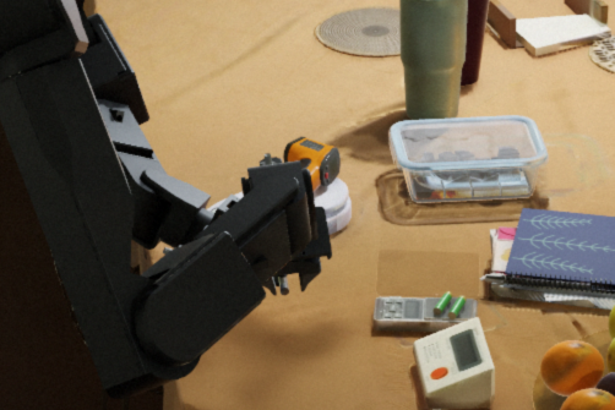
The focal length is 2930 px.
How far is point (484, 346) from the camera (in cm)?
330.7
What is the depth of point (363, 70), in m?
4.152
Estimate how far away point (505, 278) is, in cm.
351.6
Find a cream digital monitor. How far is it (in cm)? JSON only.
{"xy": [458, 382], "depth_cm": 326.5}
